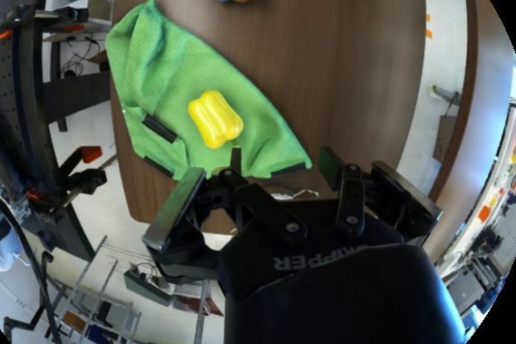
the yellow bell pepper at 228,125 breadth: 4 centimetres
